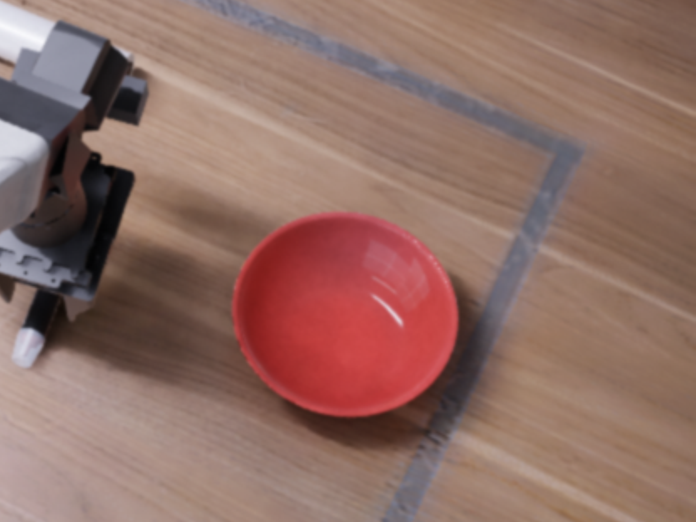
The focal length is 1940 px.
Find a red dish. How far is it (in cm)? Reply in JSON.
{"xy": [296, 305], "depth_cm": 145.0}
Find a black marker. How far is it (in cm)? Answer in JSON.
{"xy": [51, 301], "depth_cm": 143.3}
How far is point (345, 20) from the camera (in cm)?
157.0
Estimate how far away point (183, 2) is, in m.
1.574
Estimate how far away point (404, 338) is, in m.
1.437
